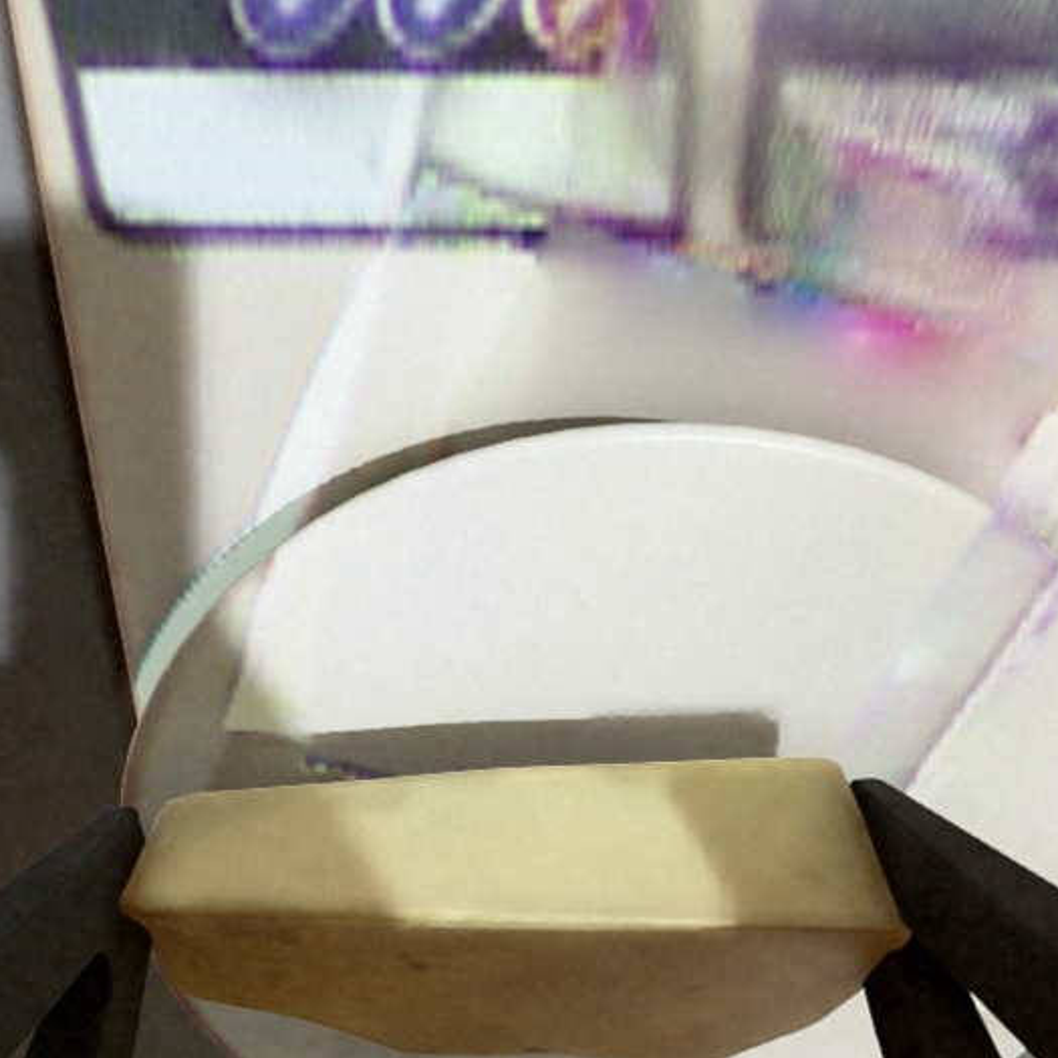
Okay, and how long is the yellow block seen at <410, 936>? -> ~75 mm
